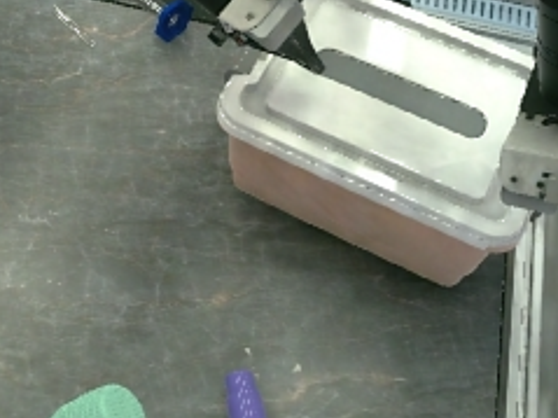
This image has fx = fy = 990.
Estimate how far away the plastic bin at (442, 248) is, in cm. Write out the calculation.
True span ≈ 24.9 cm
Edge pixels: (231, 170), (480, 263)
Span in the image = √((480 - 231)² + (263 - 170)²) = 266 px
Distance = focal length × true span / span in the image = 990 × 24.9 / 266 = 92.7 cm
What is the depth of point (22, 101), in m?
1.098
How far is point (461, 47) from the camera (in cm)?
97.3
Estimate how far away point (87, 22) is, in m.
1.169
